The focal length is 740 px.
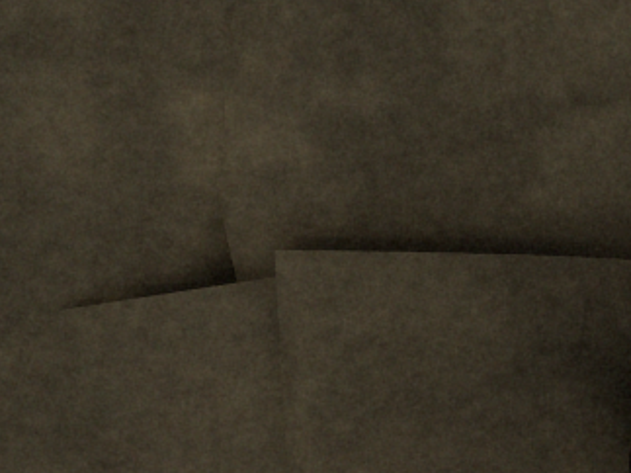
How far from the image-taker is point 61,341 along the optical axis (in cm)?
12.4

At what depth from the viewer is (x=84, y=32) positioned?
0.12m

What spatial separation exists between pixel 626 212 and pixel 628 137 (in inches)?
0.50

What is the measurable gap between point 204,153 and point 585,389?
2.89 inches

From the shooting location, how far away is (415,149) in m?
0.12

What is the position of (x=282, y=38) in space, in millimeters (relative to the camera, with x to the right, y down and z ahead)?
(-5, -31, 120)

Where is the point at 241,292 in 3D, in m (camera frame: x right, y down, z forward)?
(-0.011, 0.009, 0.123)

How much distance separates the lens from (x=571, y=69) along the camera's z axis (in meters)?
0.12

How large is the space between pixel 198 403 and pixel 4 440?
31 millimetres

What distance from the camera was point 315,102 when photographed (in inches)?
4.75

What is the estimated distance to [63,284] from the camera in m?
0.12

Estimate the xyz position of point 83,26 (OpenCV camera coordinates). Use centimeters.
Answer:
(-3.2, -3.0, 11.4)

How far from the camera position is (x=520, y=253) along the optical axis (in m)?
0.12

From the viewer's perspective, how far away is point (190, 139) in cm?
12.2

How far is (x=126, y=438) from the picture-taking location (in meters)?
0.13
